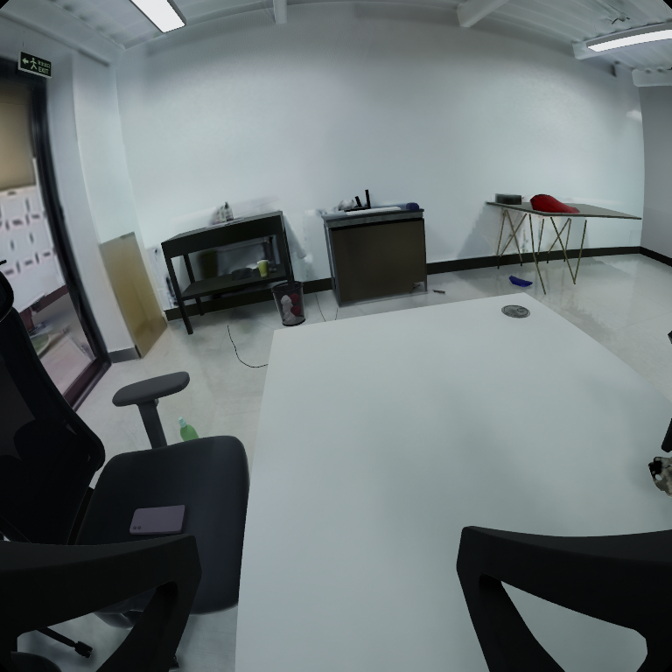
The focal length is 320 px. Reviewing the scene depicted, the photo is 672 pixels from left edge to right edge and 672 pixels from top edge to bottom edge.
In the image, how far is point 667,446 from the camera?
18.4 cm

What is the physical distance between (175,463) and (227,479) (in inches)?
7.00

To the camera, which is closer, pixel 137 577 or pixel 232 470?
pixel 137 577

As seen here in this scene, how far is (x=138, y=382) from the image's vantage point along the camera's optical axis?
775 millimetres

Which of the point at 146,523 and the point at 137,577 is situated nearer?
the point at 137,577

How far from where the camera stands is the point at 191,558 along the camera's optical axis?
62mm

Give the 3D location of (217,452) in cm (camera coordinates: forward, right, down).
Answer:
(73.5, -29.6, 29.2)

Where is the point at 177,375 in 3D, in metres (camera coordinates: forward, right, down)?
(0.765, -0.412, 0.103)

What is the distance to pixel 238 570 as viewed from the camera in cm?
46.4

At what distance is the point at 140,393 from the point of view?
2.371ft

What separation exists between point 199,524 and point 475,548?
0.673 meters

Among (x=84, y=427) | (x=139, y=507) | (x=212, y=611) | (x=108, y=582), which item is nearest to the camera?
(x=108, y=582)

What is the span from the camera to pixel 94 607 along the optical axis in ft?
0.090

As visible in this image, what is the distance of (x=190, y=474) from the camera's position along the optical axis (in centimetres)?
67.8

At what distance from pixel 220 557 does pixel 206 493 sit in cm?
17.2

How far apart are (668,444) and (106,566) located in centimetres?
40.1

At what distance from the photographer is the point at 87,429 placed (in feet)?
2.252
